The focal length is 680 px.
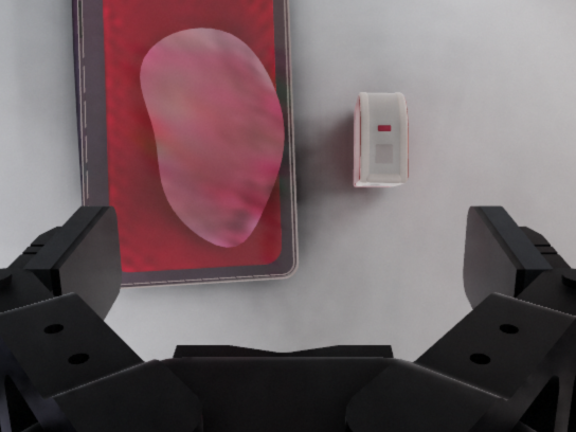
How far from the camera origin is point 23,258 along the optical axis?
137 mm

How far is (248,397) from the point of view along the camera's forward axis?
8.7cm

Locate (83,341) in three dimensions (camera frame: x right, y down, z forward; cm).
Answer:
(-2.6, 1.6, 8.8)

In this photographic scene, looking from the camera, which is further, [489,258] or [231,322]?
[231,322]

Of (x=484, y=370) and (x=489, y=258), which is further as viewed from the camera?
(x=489, y=258)

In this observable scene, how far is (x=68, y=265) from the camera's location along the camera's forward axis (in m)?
0.13

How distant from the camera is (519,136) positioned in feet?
1.00

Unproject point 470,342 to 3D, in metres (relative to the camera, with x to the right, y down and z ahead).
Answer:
(0.023, 0.016, 0.087)

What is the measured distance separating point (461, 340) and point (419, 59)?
0.23m

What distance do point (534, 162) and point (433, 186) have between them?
5.0 cm

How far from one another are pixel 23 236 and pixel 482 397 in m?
0.23

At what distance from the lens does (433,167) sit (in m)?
0.30

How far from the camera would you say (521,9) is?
30.3cm

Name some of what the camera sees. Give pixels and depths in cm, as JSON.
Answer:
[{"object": "small curved block", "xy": [372, 115], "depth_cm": 22.4}]

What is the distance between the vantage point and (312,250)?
0.939ft

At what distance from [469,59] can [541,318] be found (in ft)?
0.74

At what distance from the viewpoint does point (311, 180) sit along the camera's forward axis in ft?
0.94
